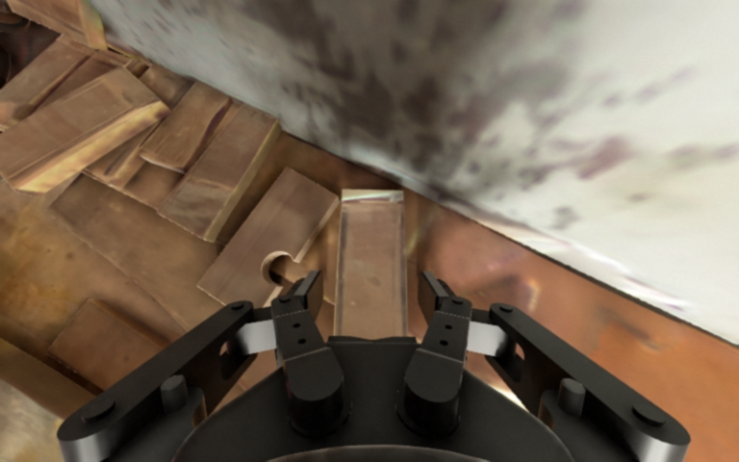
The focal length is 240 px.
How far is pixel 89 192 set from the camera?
7.23 inches

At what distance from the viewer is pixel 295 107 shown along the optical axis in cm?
15.1

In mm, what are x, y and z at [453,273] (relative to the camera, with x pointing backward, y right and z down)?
(-164, 58, 30)

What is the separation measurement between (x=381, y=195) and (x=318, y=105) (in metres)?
0.066

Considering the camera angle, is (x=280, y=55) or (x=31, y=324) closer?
(x=280, y=55)

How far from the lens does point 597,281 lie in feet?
0.566

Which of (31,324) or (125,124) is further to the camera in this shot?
(31,324)

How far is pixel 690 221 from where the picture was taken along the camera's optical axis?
0.307 ft

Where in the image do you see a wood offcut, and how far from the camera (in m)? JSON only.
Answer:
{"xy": [361, 249], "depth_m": 0.151}

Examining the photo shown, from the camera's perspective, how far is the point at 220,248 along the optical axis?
17.1 centimetres

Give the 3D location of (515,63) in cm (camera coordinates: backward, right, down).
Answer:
(-7.3, 4.5, -5.1)

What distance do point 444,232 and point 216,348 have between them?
144 millimetres

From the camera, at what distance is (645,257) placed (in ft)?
0.409

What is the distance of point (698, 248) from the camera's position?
0.340ft

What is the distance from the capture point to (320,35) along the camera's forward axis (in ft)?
0.314

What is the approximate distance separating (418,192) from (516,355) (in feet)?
0.378

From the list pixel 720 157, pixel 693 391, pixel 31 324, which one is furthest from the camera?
pixel 31 324
